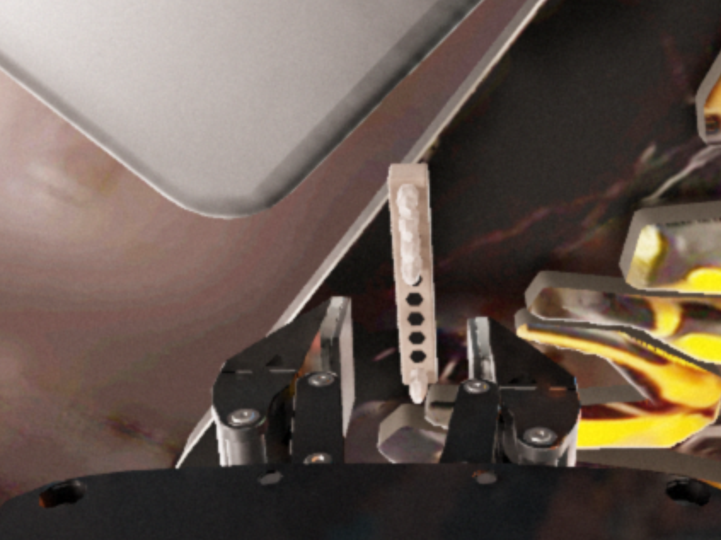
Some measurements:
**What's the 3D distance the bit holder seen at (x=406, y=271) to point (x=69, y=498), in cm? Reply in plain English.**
The actual distance between the bit holder seen at (x=406, y=271) and point (x=69, y=498) is close to 16.4cm.

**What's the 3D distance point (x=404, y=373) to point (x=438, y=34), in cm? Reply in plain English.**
The actual distance between point (x=404, y=373) and point (x=438, y=34) is close to 33.4cm.

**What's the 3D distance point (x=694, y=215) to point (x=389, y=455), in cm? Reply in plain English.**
The actual distance between point (x=694, y=215) and point (x=389, y=455) is close to 13.7cm.

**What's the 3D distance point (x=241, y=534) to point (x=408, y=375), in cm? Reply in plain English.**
The actual distance between point (x=241, y=534) and point (x=408, y=375) is close to 20.4cm.

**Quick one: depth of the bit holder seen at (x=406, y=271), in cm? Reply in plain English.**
In camera coordinates, the bit holder seen at (x=406, y=271) has a depth of 24.3cm.

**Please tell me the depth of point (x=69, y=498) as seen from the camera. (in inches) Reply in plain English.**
Measured from the camera, point (x=69, y=498) is 3.4in away.

